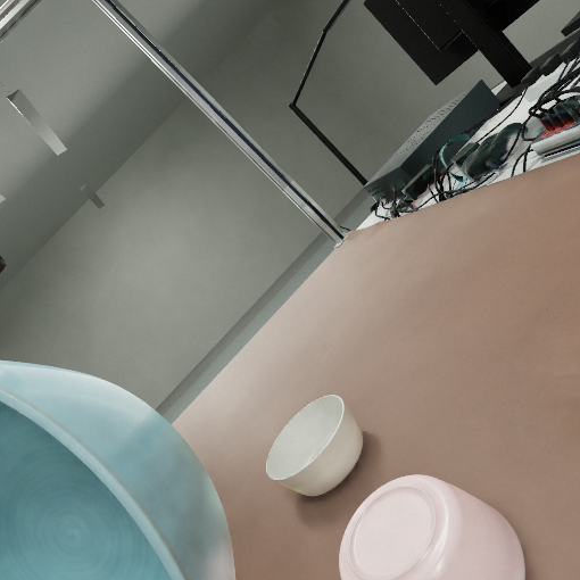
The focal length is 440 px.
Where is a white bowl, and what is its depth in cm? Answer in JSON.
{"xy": [314, 446], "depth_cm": 55.1}
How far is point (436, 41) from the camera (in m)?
1.215
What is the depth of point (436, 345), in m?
0.520
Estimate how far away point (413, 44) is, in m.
1.311
